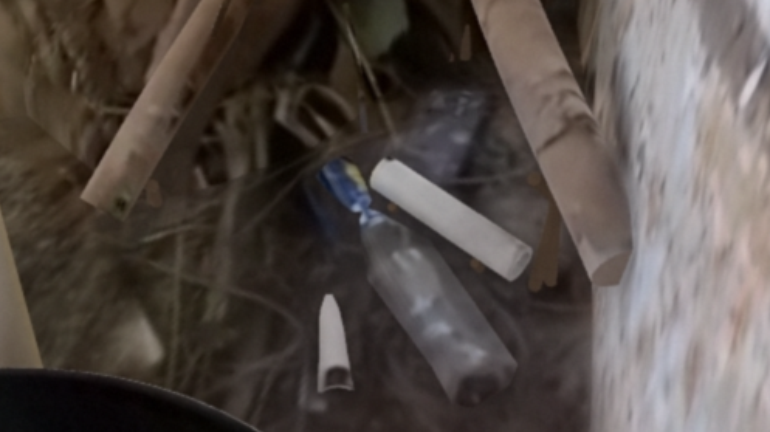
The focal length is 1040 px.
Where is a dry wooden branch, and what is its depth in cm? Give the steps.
Position in the image: (584, 209)
Endpoints: (491, 54), (552, 29)
Size in pixels = sqrt((552 - 491)**2 + (54 - 29)**2) = 66 px
Actual size ~ 2.7 cm
Depth = focal length * actual size / size in pixels = 1040 * 2.7 / 66 = 42.5 cm
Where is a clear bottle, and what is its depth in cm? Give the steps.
Position in the image: (446, 308)
Endpoints: (382, 298), (443, 257)
Size in pixels = sqrt((443 - 382)**2 + (298 - 257)**2) = 73 px
Actual size ~ 3.3 cm
Depth = focal length * actual size / size in pixels = 1040 * 3.3 / 73 = 47.0 cm
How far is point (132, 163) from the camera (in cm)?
46.6
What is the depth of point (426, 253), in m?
0.46
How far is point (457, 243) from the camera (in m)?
0.46
